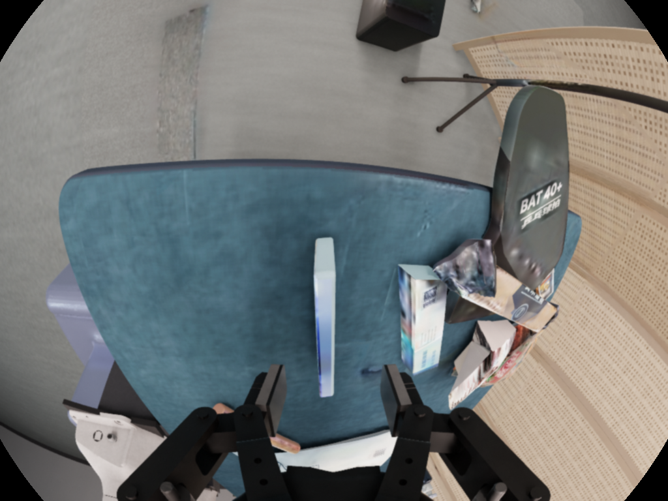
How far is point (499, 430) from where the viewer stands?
3.370 ft

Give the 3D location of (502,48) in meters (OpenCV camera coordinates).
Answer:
(0.571, -0.684, 0.578)

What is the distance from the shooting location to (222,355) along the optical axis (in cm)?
24.8

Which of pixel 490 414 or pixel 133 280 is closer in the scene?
pixel 133 280

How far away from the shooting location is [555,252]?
0.282 metres

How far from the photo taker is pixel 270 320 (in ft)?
0.782

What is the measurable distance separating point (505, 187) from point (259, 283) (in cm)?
23.8

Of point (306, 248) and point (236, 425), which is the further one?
point (306, 248)

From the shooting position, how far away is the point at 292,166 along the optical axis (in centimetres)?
18.0

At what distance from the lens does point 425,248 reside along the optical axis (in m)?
0.241

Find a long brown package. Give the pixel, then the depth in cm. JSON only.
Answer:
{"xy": [484, 278], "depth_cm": 19.3}

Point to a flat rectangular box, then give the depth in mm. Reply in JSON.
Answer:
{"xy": [323, 263], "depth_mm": 173}

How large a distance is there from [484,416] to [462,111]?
5.178 ft

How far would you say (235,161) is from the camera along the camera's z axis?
176mm

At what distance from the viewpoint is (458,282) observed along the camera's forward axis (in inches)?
8.32

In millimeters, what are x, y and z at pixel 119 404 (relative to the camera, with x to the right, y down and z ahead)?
(-377, 271, 299)

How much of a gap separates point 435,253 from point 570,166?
96.5 cm

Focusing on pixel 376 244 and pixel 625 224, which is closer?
pixel 376 244

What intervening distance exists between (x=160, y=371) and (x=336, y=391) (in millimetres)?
229

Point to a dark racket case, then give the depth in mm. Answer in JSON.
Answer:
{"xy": [523, 217], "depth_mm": 230}
